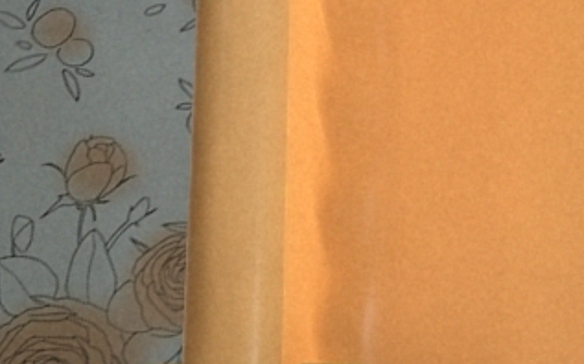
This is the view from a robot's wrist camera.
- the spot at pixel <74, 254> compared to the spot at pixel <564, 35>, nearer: The spot at pixel <564, 35>.
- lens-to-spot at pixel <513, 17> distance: 14.9 centimeters.
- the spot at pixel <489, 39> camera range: 14.8 centimeters.
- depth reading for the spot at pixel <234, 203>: 7.4 centimeters.
